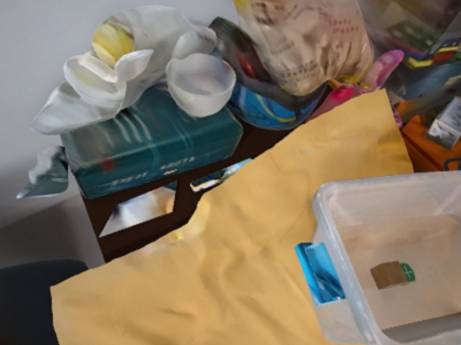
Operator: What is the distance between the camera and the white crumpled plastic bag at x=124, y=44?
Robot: 31.4cm
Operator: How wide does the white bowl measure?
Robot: 10.2cm
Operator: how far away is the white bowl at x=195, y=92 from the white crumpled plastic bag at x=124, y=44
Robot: 13.8cm
